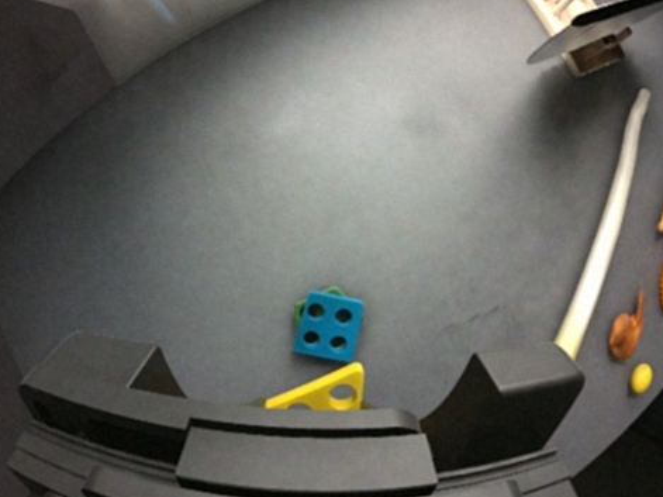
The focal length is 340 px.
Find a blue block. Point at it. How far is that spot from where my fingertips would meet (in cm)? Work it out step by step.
Where the fingertips would meet: at (309, 406), depth ≈ 14.5 cm
Blue block: at (325, 349), depth ≈ 22.4 cm
Ahead = object depth - fingertip depth = 22.4 - 14.5 = 7.9 cm
Right of the fingertips ≈ 1.2 cm
Down from the fingertips ≈ 0.1 cm
Total distance = √(ahead² + right² + down²) = √(7.9² + 1.2² + 0.1²) = 8.0 cm
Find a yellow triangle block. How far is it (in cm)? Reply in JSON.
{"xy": [308, 393], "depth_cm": 13.8}
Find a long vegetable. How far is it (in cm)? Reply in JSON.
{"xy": [598, 262], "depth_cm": 21.5}
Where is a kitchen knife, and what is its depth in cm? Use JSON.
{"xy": [611, 17], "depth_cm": 10.3}
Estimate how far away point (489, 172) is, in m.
0.241
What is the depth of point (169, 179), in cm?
25.1
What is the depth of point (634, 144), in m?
0.212
